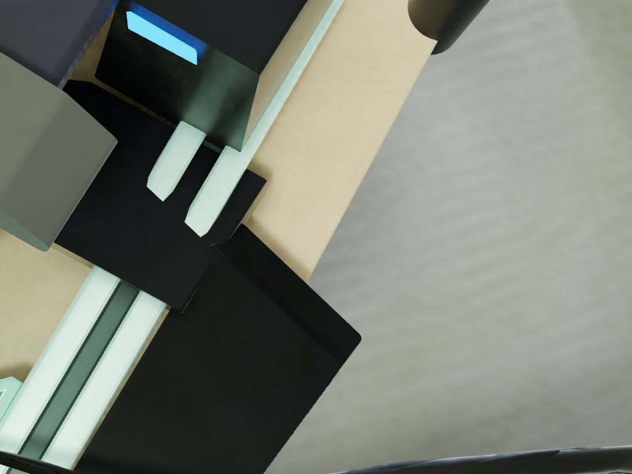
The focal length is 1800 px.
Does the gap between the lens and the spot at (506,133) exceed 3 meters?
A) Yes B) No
B) No
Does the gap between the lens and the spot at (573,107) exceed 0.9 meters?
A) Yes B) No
A) Yes
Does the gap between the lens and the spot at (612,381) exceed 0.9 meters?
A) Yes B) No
A) Yes
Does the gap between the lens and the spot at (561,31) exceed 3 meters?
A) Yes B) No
B) No
